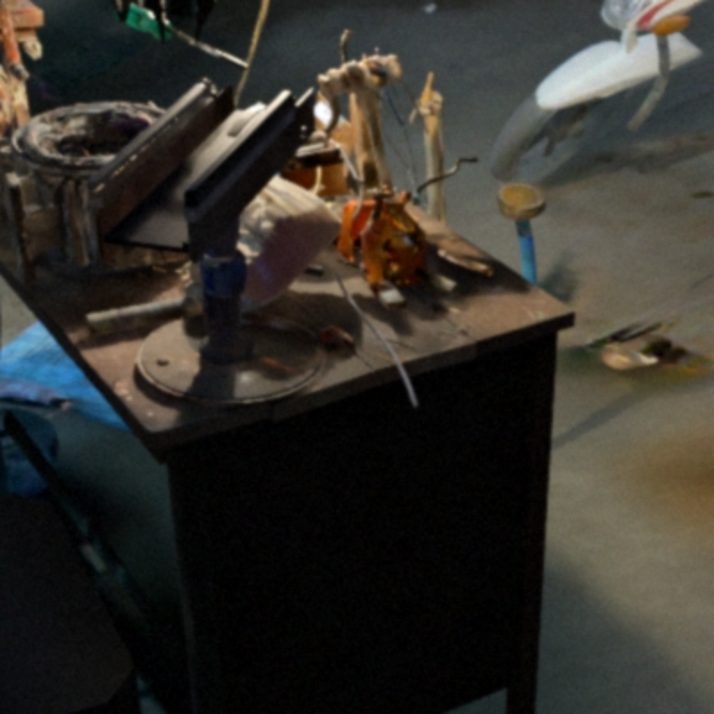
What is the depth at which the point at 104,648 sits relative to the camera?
241.3 cm

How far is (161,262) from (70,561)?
2.000ft

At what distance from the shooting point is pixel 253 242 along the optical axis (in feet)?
6.936

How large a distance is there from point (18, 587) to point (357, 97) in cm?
95.2

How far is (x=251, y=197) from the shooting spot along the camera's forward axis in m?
1.909

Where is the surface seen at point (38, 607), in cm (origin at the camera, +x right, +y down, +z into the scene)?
(-50.1, 39.5, 250.4)

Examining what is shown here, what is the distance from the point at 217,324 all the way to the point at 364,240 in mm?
317

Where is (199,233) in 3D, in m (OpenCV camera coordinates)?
(-0.173, -0.136, 1.761)

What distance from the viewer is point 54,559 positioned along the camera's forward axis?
261.5cm

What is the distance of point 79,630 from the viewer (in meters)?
2.452

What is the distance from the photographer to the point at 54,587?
2548 millimetres

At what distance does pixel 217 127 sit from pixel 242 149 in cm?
24.2

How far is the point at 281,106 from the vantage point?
1965 mm

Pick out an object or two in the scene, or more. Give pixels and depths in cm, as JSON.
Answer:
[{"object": "dark angled plate", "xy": [195, 167], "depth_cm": 196.6}, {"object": "round-based metal stand", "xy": [187, 369], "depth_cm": 202.6}]

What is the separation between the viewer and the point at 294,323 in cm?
215.4
